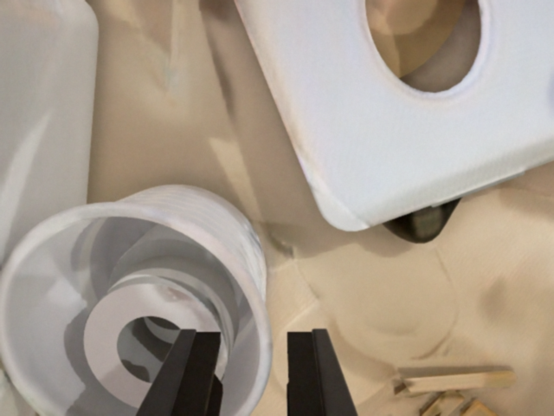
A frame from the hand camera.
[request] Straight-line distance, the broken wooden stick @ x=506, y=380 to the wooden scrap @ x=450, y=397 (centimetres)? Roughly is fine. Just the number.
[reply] 3
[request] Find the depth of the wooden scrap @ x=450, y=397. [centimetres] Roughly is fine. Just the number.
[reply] 23
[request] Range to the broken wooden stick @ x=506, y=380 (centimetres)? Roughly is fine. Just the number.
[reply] 23
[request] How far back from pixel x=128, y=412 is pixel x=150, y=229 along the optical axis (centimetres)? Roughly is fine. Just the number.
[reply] 3
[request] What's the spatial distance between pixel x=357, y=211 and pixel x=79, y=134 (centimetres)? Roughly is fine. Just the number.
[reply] 12
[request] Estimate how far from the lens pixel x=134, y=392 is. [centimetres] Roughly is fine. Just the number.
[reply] 18
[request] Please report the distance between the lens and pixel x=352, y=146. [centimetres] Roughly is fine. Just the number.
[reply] 18
